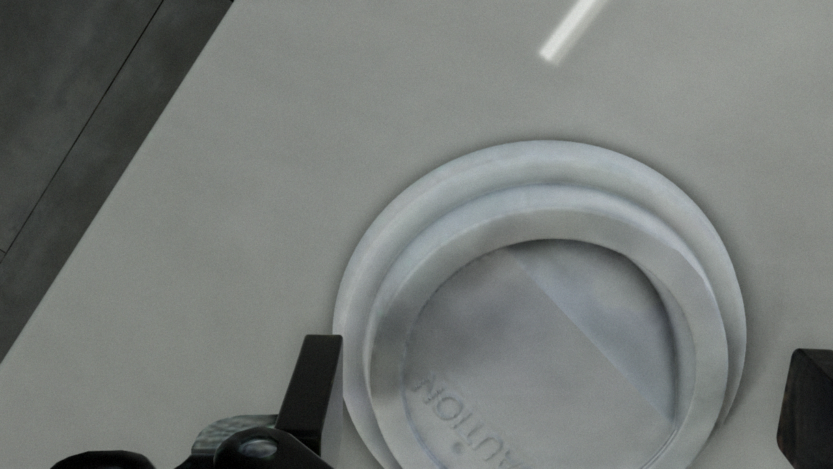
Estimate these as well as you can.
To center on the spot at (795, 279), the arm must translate right.
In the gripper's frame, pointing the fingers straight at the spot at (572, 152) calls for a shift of 0.4 centimeters to the right and 4.1 centimeters up.
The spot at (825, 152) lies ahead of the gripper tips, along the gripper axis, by 1.5 centimeters.
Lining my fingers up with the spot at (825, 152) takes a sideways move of 5.8 centimeters to the right.
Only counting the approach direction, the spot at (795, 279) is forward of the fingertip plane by 1.4 centimeters.
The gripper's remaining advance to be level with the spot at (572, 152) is 1.1 centimeters.
